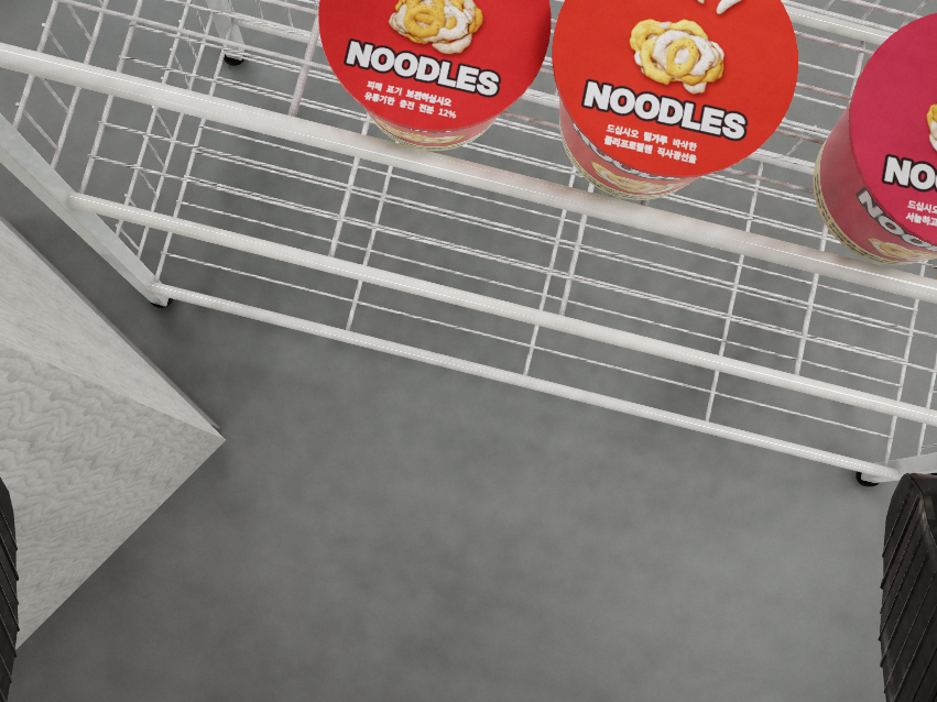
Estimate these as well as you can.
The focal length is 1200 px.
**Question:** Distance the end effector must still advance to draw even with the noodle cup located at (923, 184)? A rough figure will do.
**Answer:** 0.27 meters

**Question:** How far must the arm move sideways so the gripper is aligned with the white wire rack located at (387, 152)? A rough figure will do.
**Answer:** 0.04 meters to the left

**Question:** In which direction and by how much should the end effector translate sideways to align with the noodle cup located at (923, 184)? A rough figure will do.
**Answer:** 0.17 meters to the right

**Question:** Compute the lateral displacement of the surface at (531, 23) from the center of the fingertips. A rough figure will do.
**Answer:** 0.02 meters to the right

